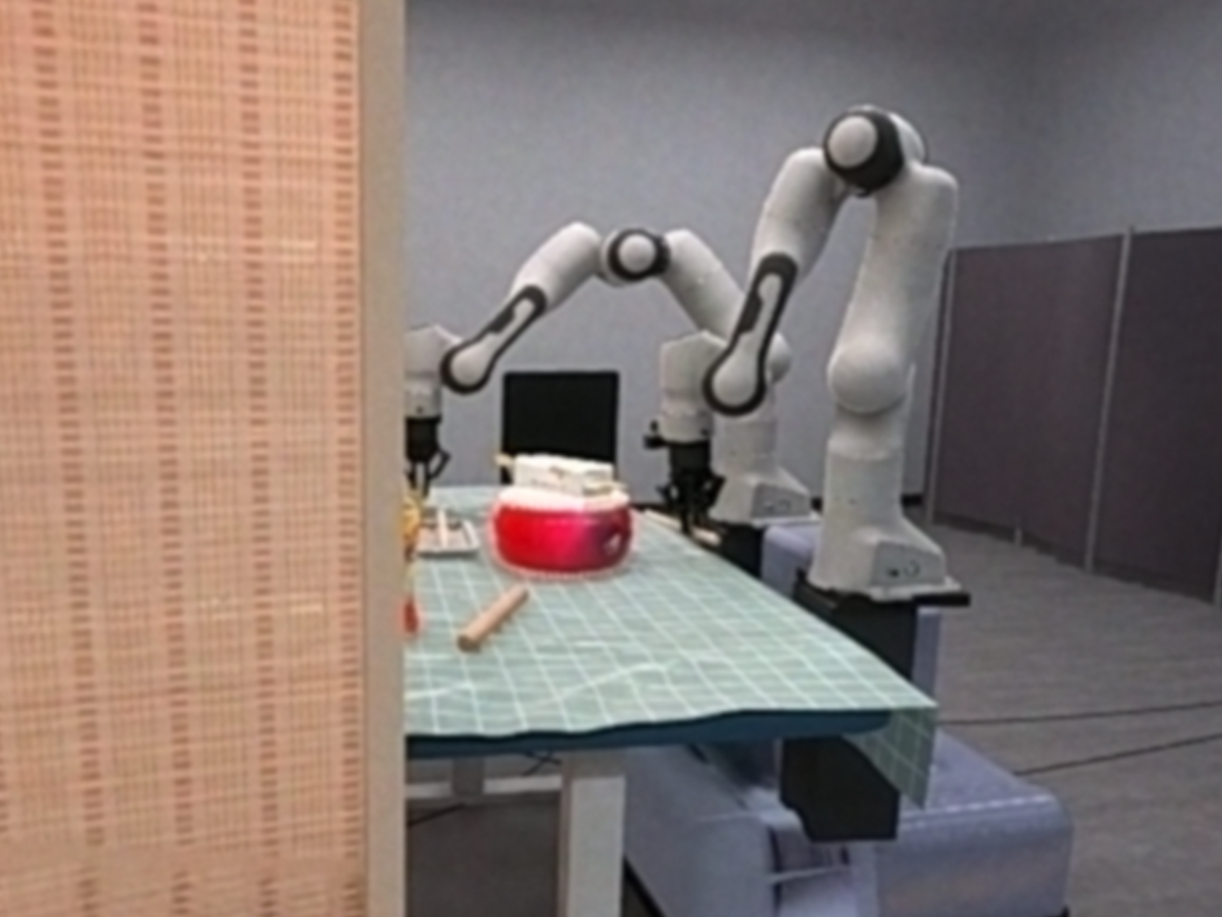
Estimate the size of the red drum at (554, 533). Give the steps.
Actual span ≈ 23.2 cm
Endpoints: (492, 533), (632, 533)
Span in the image = 632 − 492 = 140 px
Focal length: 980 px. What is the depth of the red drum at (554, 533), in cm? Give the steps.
Depth = focal length × actual span / span in the image = 980 × 23.2 / 140 = 162.4 cm
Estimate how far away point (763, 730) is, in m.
1.09
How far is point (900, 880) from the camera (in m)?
1.61
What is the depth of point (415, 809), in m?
2.33
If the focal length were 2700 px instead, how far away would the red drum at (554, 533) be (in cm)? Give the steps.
Depth = focal length × actual span / span in the image = 2700 × 23.2 / 140 = 447.4 cm
